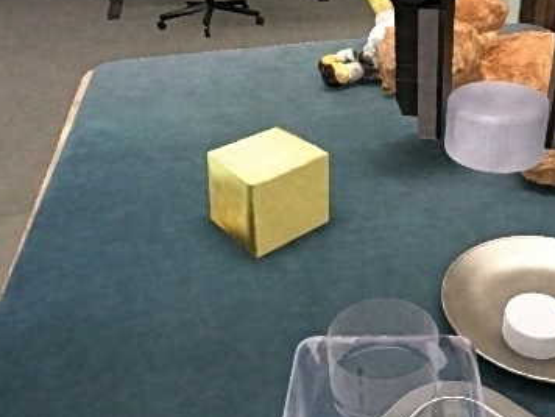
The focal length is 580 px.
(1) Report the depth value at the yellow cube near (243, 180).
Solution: 414 mm.
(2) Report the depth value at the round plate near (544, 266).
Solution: 381 mm.
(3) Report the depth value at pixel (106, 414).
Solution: 339 mm.
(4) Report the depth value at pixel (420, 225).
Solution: 445 mm.
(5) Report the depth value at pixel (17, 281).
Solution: 449 mm.
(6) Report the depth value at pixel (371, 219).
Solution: 461 mm.
